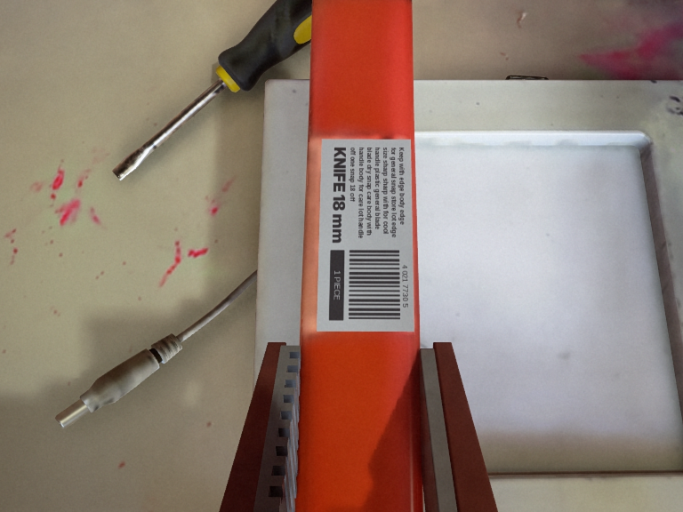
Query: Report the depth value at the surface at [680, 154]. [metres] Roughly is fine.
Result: Approx. 0.23 m
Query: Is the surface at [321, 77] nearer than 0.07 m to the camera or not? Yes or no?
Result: No
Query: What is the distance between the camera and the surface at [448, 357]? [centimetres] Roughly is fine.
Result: Approx. 12 cm
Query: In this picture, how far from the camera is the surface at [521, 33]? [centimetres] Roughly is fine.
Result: Approx. 26 cm
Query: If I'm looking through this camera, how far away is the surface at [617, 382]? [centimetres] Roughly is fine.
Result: Approx. 21 cm
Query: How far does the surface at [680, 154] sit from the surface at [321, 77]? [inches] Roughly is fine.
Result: Approx. 6 in
